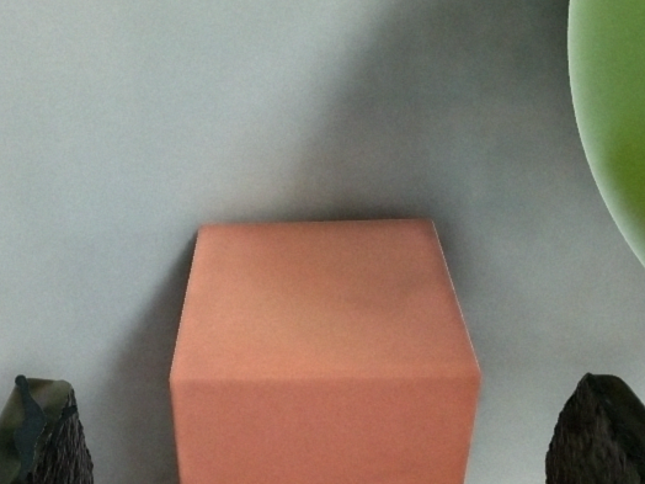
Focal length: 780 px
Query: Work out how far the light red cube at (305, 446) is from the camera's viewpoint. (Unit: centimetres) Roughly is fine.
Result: 9
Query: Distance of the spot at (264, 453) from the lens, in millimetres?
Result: 90
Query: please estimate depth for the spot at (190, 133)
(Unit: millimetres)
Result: 107
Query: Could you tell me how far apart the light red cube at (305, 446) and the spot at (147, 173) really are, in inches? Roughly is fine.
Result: 2
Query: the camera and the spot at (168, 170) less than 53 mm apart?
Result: no
